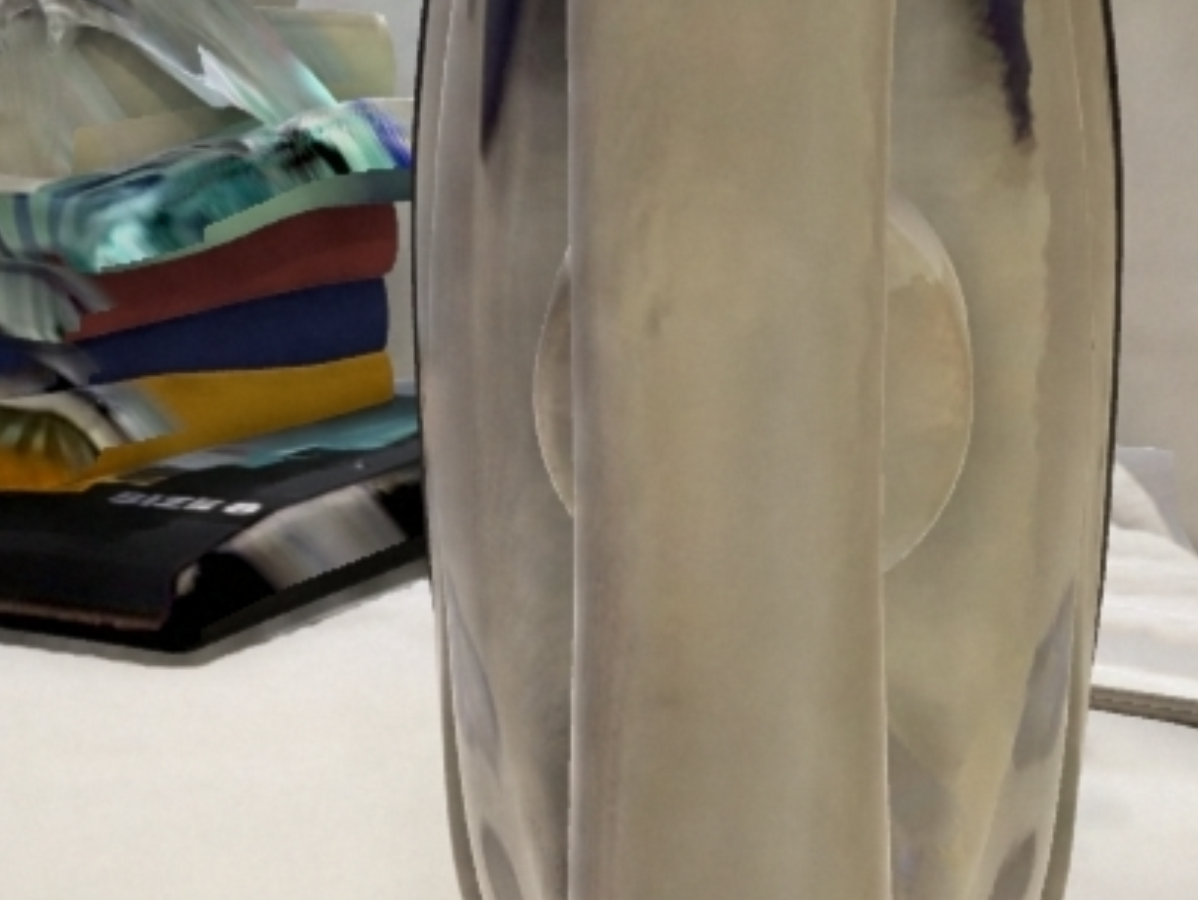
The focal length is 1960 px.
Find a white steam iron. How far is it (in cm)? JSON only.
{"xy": [859, 232], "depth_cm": 14.7}
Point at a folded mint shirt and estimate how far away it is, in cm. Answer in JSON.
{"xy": [137, 202], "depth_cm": 53.9}
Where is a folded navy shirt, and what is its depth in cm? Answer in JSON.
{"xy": [202, 338], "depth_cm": 60.5}
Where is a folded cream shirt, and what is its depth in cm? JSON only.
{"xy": [1, 96], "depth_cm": 54.7}
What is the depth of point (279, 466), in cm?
58.2
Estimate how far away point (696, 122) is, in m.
0.141
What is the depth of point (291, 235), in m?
0.628
